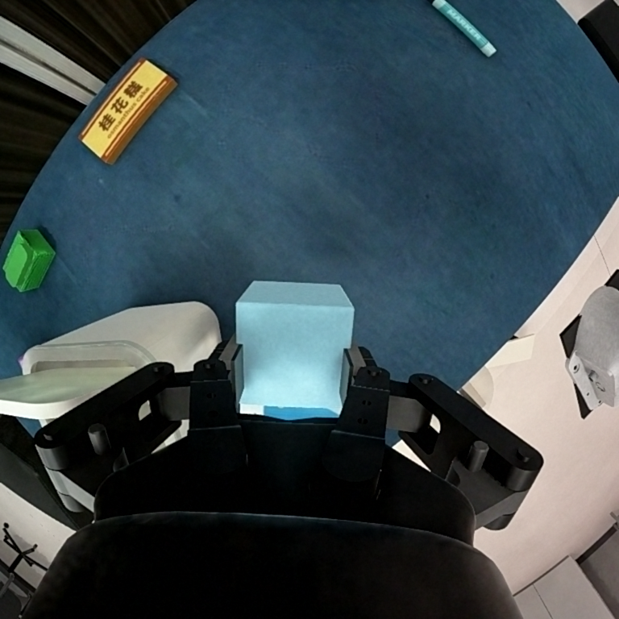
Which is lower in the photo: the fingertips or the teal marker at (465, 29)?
In the photo, the fingertips appear lower than the teal marker at (465, 29).

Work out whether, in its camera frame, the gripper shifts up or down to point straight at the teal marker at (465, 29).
Up.

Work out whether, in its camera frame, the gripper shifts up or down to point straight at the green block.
Up.

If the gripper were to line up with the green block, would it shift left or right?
Should be left.

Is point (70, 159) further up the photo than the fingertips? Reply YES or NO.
YES.

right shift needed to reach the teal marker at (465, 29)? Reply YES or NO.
YES

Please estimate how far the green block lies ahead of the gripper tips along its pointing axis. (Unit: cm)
The green block is 14.9 cm ahead.

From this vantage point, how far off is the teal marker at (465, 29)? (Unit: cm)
Approximately 25.6 cm.

